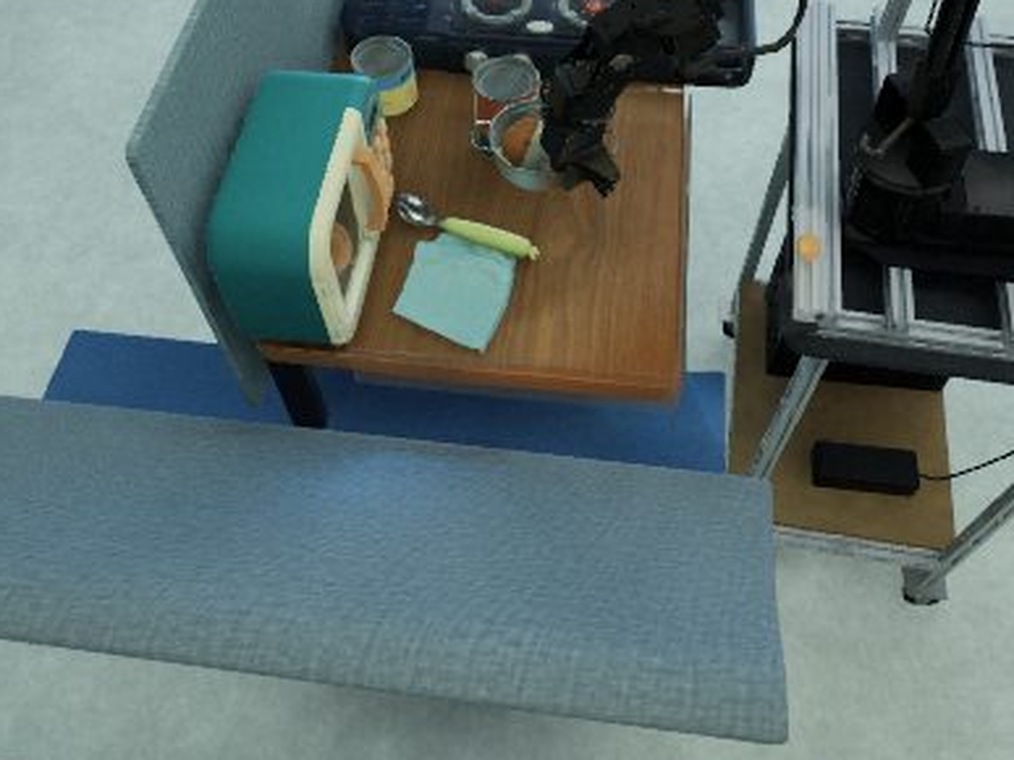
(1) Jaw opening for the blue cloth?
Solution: Around 104 mm, I'd say.
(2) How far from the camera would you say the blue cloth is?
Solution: About 882 mm.
